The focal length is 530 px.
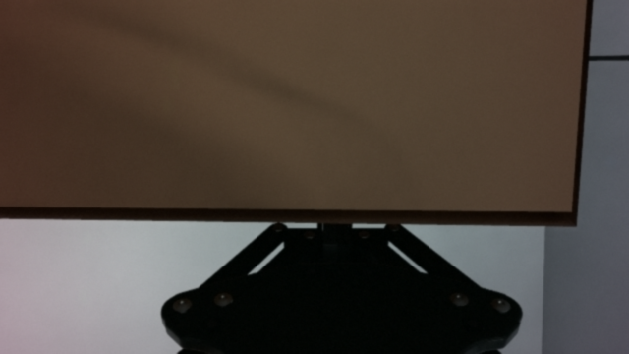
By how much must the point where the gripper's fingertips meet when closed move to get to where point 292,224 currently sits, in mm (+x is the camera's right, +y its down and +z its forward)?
(-24, 30, 224)

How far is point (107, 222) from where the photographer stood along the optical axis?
1.184 ft

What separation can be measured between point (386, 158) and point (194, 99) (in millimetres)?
54

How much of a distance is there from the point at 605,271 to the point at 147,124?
53.4 cm

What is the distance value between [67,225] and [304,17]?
27.8 centimetres

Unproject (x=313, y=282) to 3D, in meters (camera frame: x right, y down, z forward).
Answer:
(0.000, 0.028, 0.142)

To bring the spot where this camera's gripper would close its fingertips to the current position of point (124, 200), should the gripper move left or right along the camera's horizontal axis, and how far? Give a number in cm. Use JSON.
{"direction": "left", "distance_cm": 6.2}

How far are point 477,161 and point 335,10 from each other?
0.052 m

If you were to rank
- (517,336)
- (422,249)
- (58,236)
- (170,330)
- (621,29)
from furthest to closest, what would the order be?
(517,336) → (621,29) → (58,236) → (422,249) → (170,330)

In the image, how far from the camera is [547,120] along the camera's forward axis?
130mm

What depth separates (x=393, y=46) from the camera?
0.132 m

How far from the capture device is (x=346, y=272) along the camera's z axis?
5.72 inches

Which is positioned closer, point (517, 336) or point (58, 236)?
point (58, 236)

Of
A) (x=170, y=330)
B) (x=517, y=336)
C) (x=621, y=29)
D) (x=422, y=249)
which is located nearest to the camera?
(x=170, y=330)

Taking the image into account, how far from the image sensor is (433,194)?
0.139m

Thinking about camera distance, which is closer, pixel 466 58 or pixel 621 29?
pixel 466 58

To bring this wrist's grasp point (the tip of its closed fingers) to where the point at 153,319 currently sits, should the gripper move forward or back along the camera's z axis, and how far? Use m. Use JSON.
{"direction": "forward", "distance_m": 0.188}

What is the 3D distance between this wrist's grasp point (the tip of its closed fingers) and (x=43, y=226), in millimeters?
233

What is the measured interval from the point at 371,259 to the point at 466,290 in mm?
30

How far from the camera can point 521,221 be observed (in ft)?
0.461

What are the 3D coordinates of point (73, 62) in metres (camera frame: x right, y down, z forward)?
(-0.067, -0.032, 0.147)

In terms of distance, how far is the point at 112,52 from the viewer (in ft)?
0.475

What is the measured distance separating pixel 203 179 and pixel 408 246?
0.063 metres

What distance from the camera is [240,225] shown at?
1.325 ft

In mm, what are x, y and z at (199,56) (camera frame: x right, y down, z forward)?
(-30, -32, 141)

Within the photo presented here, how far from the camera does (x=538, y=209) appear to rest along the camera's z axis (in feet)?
0.444
